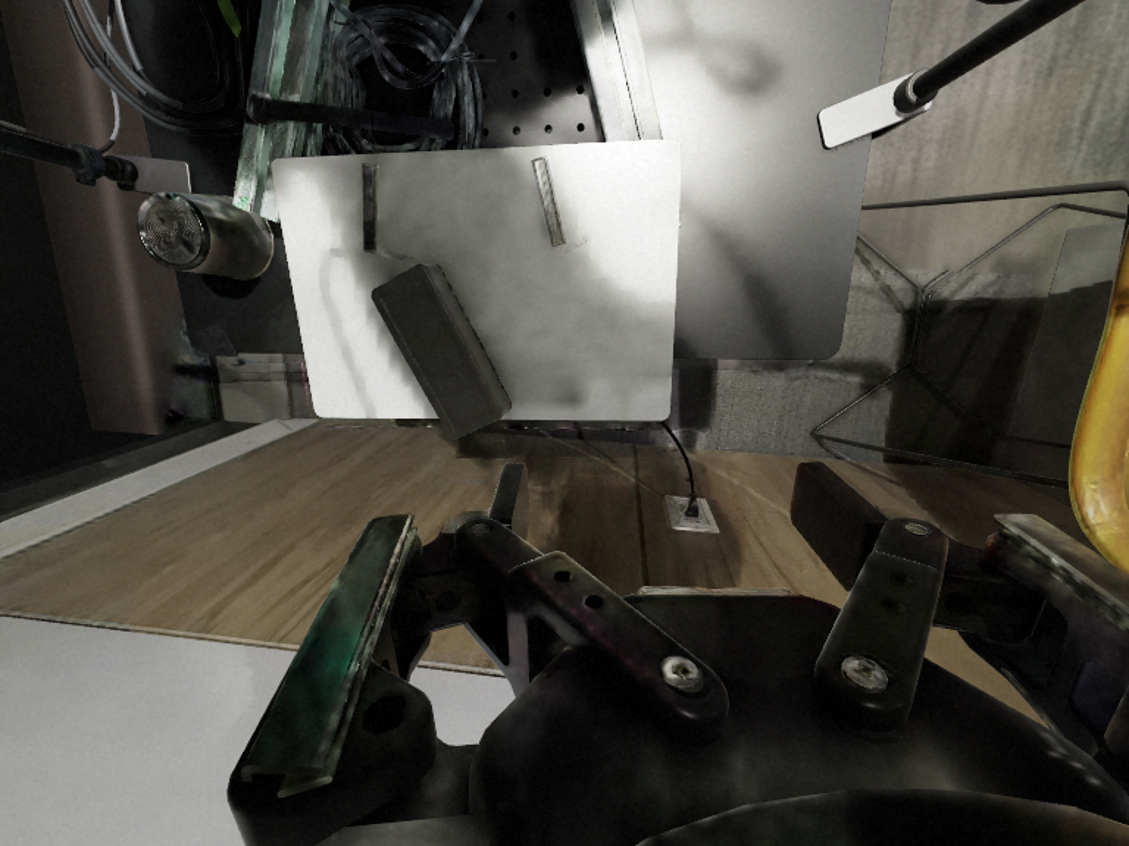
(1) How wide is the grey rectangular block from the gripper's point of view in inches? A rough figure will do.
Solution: 2 in
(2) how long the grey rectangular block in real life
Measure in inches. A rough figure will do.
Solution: 5 in
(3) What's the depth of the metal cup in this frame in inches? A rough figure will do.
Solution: 16 in
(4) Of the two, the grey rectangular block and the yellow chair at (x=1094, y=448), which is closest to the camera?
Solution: The grey rectangular block
